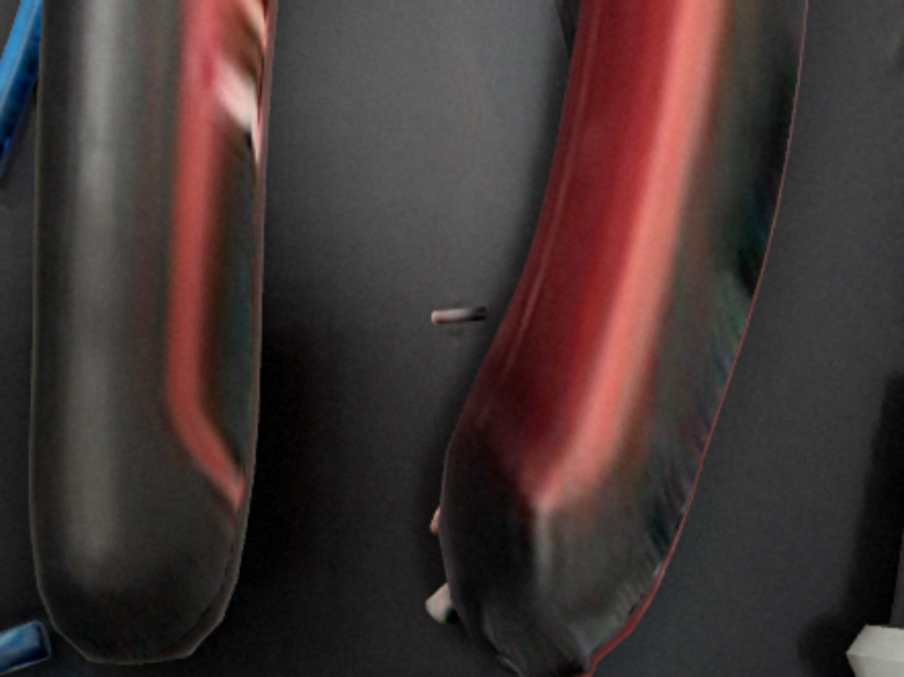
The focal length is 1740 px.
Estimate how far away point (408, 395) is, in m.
0.148
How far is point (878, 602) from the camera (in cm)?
15.0
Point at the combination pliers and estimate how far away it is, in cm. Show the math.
Pixel: (543, 442)
Opposite edges: (511, 296), (735, 363)
Span in the image = √((735 - 511)² + (363 - 296)²) = 234 px
Physical span ≈ 1.7 cm
Depth = focal length · physical span / span in the image = 1740 · 1.7 / 234 = 12.6 cm
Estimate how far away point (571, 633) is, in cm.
12.9
